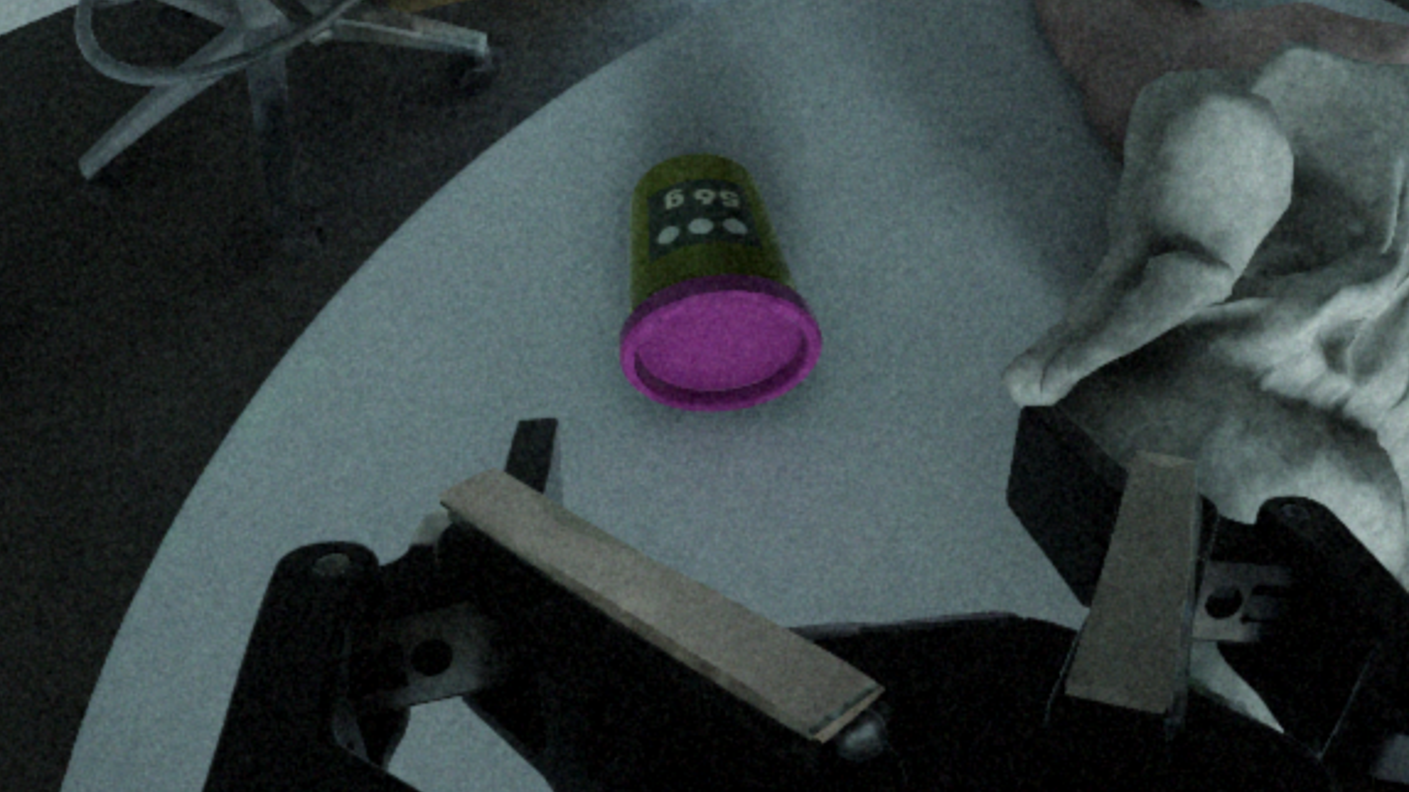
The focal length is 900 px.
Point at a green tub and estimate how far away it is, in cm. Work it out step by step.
Location: (724, 222)
Opposite edges: (630, 236), (771, 217)
Span in pixels = √((771 − 630)² + (236 − 217)²) = 142 px
Physical span ≈ 3.7 cm
Depth = focal length × physical span / span in pixels = 900 × 3.7 / 142 = 23.5 cm
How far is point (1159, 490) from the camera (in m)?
0.105
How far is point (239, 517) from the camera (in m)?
0.224
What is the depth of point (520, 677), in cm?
11.6
